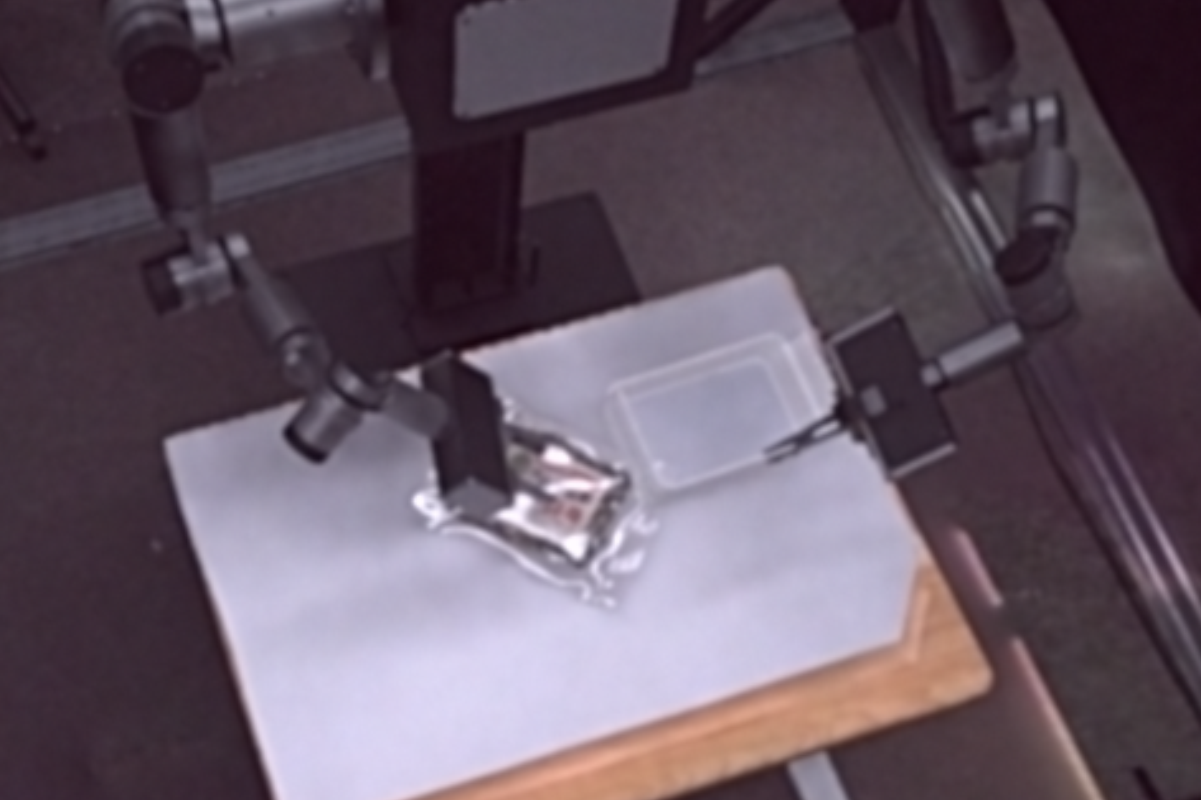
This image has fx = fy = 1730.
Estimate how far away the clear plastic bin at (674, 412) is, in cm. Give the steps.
True size: about 24.0 cm
Opposite edges: (619, 451), (829, 379)
Size in pixels = sqrt((829 - 619)^2 + (451 - 379)^2) = 222 px
Distance = focal length * true size / size in pixels = 1730 * 24.0 / 222 = 187.0 cm
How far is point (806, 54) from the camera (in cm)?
308.1
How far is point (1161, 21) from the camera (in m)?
2.853
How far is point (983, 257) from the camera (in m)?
2.888
